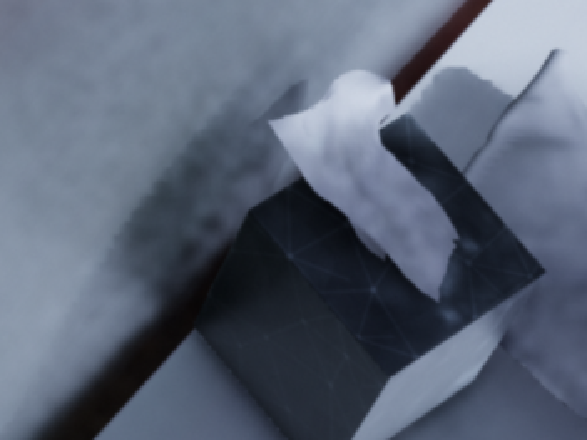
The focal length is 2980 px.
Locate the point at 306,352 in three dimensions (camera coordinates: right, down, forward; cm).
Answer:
(0.7, 6.6, 148.9)

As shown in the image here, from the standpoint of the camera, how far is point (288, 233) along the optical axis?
146.5cm

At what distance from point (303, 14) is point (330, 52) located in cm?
13.1

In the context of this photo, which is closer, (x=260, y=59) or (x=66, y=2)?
(x=66, y=2)

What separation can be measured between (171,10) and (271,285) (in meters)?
0.394

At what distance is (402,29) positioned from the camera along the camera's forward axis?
161.1 centimetres

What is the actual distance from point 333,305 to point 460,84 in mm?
279

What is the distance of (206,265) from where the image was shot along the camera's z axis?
1587 mm

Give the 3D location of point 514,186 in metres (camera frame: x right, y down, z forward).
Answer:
(0.119, -0.018, 1.599)

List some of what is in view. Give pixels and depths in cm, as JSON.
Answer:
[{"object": "dark gray tissue box", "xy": [273, 317], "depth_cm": 149.8}]

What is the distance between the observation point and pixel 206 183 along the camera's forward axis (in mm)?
1418

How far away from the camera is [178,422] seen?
5.049ft

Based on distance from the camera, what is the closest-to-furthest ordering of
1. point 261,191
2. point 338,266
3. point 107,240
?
point 107,240, point 338,266, point 261,191

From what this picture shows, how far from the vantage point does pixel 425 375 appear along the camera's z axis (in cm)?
149.5

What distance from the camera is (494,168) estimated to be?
1.611 m

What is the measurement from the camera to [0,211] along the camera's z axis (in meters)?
1.092

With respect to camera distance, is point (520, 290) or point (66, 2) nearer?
point (66, 2)

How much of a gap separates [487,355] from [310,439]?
0.355 feet
